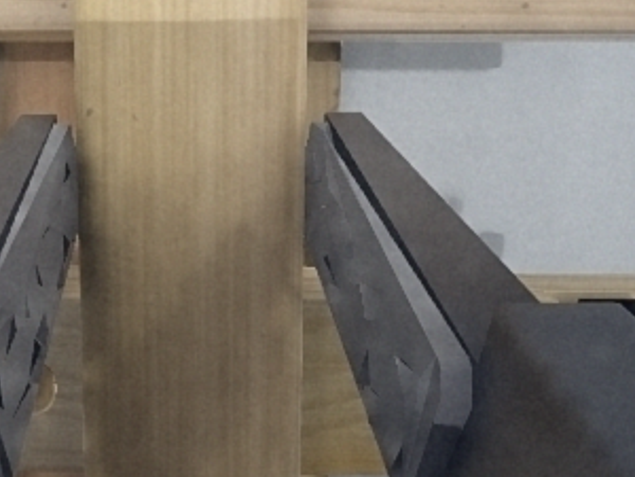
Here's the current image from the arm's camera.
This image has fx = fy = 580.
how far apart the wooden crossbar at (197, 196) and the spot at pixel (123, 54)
~19 millimeters
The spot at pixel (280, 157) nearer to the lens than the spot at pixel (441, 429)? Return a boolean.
false
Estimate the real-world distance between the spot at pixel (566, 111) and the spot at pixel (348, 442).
122 millimeters
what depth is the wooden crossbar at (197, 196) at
68 millimeters.
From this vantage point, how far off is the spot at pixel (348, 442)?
Close to 116 millimeters.
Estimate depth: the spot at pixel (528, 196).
It's about 192 millimeters away.
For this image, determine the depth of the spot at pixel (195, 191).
Around 67 millimeters.
